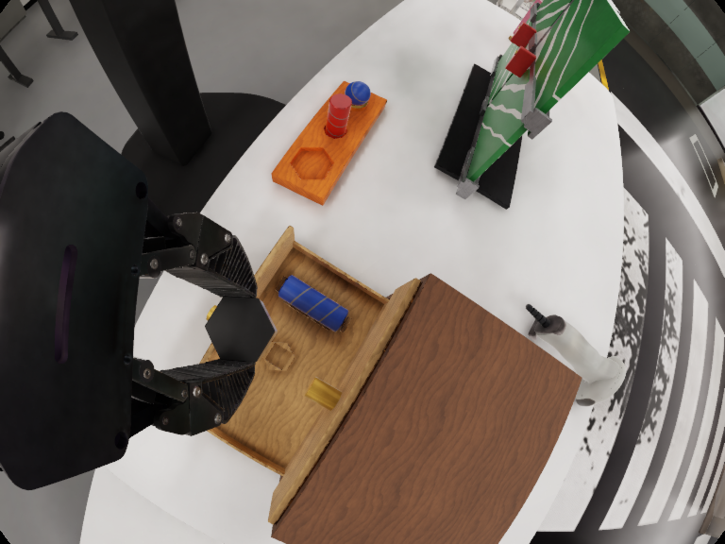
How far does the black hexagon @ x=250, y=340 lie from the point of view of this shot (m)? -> 0.175 m
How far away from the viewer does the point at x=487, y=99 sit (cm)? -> 37.6 cm
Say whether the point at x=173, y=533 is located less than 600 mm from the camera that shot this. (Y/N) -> Y
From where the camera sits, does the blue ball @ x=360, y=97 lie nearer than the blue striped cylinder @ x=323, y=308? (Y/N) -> N
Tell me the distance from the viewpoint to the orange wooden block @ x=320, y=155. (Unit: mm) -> 332 mm
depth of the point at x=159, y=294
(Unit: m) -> 0.277 m
